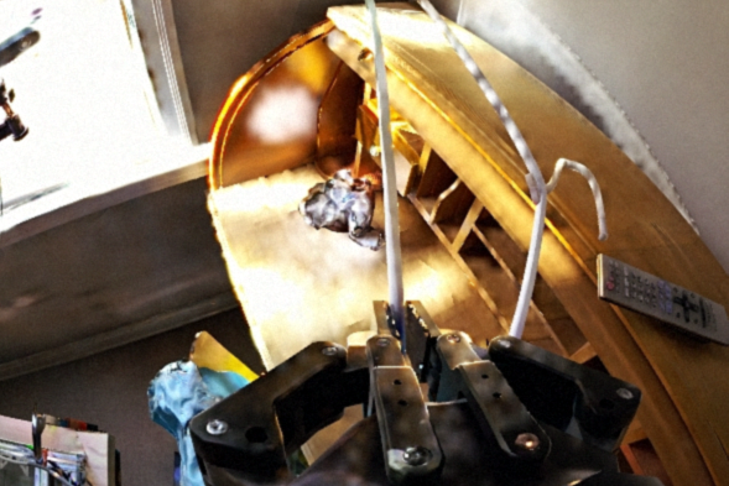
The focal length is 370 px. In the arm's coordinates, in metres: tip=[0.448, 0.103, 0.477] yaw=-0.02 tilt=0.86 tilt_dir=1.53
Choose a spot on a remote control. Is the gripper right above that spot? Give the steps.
Remote control: at (614, 273)
Where the gripper would land: (337, 432)
Offset right in the picture ≈ 0.240 m
Offset up in the picture ≈ 0.066 m
Picture right, in the arm's axes = (cos(yaw), sin(yaw)) = (cos(-0.02), sin(-0.02)) = (1.000, -0.020)
Picture up, in the arm's axes = (-sin(yaw), cos(yaw)) = (0.020, 1.000)
Move = offset right × picture right + offset up × picture up = 0.240 × (1.000, -0.020) + 0.066 × (0.020, 1.000) = (0.241, 0.061) m
Goal = tip + move = (0.448, 0.103) + (0.241, 0.061) = (0.689, 0.164) m
Distance to move = √(0.241² + 0.061²) = 0.249 m
Lined up (within 0.02 m)? 0.249 ≥ 0.02, so no
